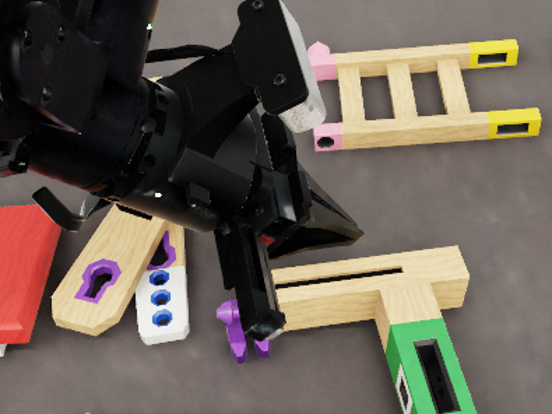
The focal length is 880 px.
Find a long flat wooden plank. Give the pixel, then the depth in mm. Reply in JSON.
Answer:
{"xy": [148, 316], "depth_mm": 542}

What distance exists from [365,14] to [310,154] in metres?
0.17

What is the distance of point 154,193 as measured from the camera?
38.2 cm

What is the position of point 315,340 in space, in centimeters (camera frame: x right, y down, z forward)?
(2.4, 8.1, 53.2)

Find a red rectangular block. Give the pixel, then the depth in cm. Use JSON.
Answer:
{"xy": [10, 253], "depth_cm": 56.7}

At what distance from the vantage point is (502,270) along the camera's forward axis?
1.825 ft

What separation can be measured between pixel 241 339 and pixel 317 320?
47 millimetres

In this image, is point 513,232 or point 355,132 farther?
point 355,132

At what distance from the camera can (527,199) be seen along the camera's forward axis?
595mm

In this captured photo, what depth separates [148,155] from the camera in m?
0.37

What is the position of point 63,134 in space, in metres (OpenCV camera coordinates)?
(-0.084, -0.029, 0.347)

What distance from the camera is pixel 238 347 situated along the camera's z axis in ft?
1.70

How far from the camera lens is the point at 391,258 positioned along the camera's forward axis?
521 millimetres

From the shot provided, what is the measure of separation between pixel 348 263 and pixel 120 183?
181 mm

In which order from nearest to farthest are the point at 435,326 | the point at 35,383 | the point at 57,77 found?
the point at 57,77, the point at 435,326, the point at 35,383

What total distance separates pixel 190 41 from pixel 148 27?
1.256 feet

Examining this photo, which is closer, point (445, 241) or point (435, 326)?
point (435, 326)

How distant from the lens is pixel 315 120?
0.37 metres

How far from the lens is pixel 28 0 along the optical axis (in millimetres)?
289
